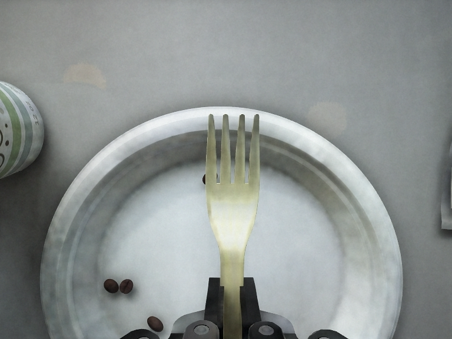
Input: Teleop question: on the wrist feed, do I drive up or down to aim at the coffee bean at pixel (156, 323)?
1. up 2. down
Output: 2
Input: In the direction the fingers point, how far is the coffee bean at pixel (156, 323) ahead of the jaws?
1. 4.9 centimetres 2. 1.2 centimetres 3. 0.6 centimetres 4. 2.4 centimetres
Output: 1
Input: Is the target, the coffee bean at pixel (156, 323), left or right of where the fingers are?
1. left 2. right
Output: 1
